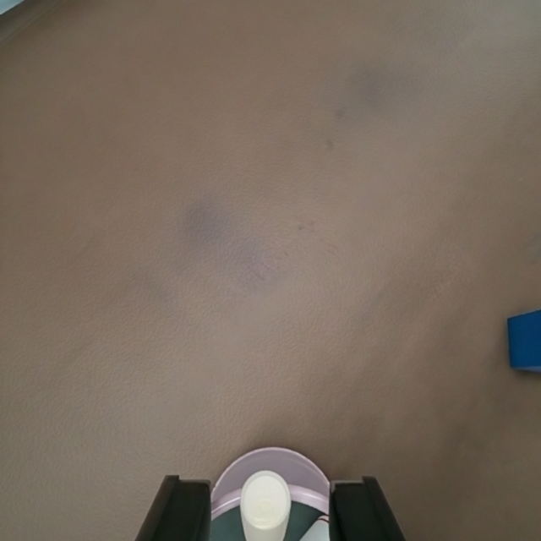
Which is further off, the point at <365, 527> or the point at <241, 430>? point at <241, 430>
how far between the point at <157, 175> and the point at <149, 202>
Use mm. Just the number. 25
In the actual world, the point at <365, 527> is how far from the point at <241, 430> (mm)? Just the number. 138
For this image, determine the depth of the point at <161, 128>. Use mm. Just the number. 290
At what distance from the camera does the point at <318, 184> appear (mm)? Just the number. 274
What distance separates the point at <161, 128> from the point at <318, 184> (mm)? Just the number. 142
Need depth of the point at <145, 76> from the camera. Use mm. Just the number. 307
